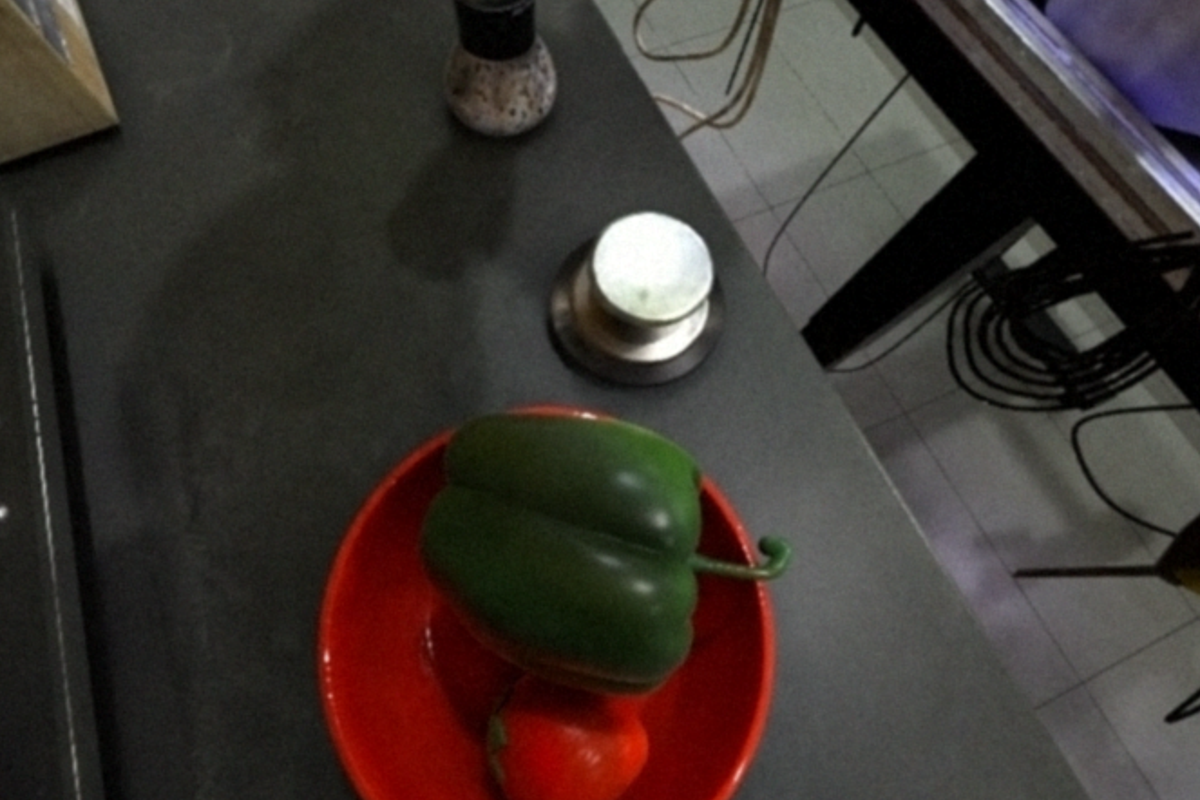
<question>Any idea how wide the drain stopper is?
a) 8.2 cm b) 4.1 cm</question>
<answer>a) 8.2 cm</answer>
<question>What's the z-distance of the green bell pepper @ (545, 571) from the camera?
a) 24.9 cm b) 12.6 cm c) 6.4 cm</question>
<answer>b) 12.6 cm</answer>
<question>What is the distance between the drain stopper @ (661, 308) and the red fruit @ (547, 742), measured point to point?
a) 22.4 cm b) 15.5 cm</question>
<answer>b) 15.5 cm</answer>
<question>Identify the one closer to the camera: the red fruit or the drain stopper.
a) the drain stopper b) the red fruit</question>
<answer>b) the red fruit</answer>
